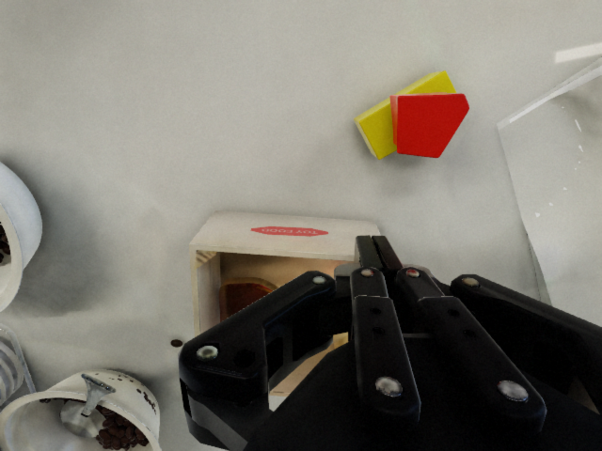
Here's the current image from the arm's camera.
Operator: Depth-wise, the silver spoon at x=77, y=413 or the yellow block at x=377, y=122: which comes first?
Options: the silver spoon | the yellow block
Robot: the yellow block
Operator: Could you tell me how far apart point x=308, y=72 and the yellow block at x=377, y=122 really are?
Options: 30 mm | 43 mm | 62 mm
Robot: 62 mm
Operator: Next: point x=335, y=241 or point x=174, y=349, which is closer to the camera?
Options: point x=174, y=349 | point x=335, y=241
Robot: point x=335, y=241
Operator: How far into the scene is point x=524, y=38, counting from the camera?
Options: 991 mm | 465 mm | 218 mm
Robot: 218 mm
